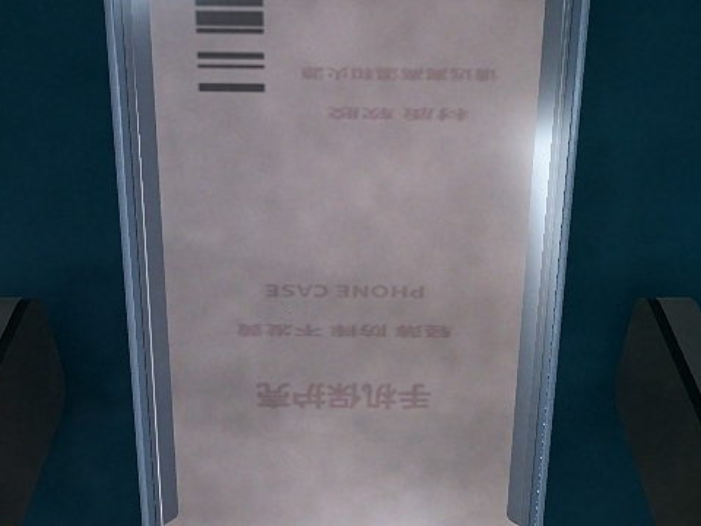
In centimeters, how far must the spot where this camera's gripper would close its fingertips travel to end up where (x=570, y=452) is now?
5.2

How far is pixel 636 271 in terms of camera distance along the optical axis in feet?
0.47

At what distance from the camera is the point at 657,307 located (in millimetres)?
117

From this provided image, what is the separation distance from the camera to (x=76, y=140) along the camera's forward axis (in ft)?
0.44

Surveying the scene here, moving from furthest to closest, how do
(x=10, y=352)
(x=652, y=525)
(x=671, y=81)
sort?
(x=652, y=525) > (x=671, y=81) > (x=10, y=352)

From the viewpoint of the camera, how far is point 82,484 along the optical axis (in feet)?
0.50

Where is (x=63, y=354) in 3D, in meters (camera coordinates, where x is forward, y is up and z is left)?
(0.146, -0.016, 0.049)

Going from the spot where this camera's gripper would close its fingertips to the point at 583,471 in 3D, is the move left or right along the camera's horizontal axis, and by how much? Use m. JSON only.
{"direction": "right", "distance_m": 0.043}

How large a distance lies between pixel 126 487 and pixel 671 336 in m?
0.10

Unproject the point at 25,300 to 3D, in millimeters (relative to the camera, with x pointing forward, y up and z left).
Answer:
(118, -5, 45)

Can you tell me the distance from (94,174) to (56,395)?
0.04m

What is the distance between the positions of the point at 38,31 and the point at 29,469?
65mm

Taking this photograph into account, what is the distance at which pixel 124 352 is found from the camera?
0.478 ft

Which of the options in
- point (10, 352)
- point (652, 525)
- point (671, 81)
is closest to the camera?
point (10, 352)

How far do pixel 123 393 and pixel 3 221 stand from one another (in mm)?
35

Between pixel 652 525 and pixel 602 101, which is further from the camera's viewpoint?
pixel 652 525

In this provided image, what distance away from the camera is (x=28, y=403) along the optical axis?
0.12 m

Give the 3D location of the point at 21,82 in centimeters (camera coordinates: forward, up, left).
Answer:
(13.2, 2.8, 5.1)

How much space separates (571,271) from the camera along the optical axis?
0.14m

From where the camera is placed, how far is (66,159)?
0.14 m

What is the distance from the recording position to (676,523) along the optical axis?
107mm

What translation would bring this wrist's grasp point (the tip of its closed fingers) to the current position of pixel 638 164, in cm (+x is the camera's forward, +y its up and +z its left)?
(0.4, 2.4, -4.8)

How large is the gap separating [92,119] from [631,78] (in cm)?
8.4

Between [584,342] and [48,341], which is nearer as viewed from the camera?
[48,341]

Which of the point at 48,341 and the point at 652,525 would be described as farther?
the point at 652,525

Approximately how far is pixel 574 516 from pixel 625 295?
43mm

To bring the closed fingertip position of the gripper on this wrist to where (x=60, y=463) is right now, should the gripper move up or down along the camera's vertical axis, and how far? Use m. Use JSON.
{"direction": "down", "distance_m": 0.028}
